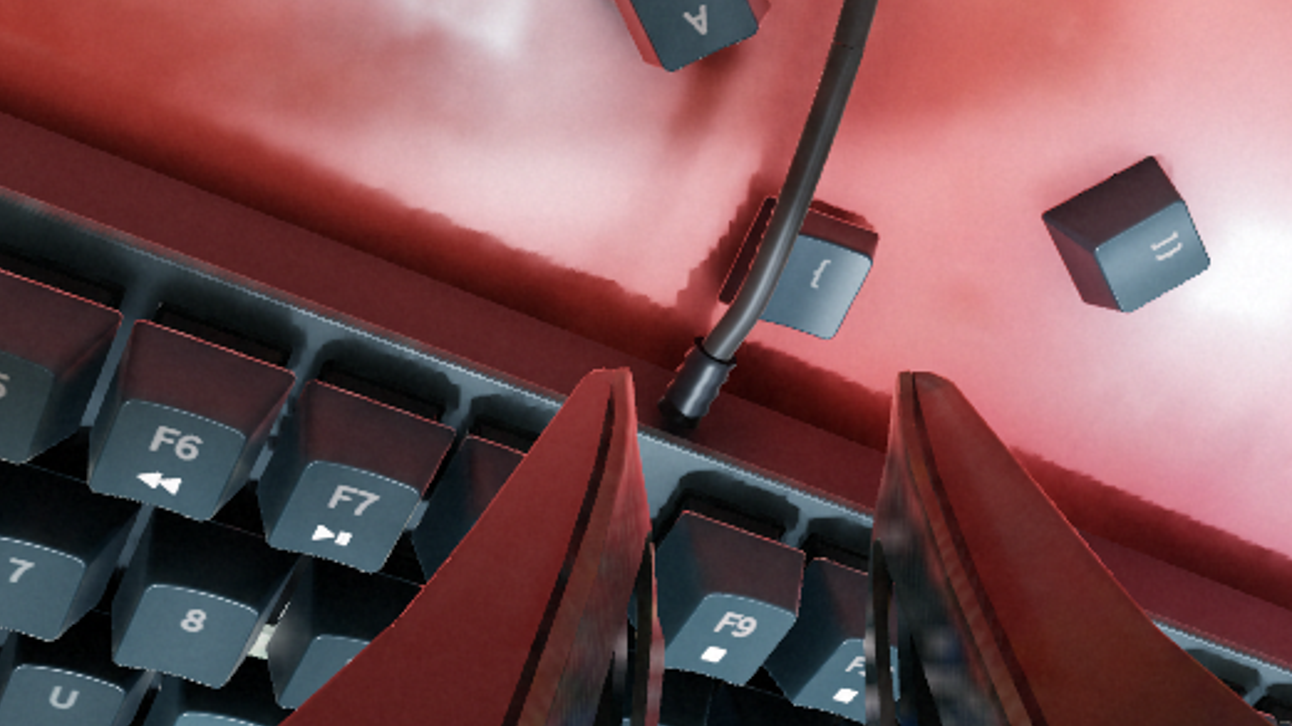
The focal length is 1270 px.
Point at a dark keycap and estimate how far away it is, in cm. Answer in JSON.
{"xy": [1109, 234], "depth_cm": 17.5}
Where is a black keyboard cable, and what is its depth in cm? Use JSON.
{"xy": [822, 125], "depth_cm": 15.5}
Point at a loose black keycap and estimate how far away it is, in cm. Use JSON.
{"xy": [680, 13], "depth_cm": 15.5}
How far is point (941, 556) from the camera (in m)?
0.069
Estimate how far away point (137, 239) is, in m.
0.143
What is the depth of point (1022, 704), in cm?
5.6
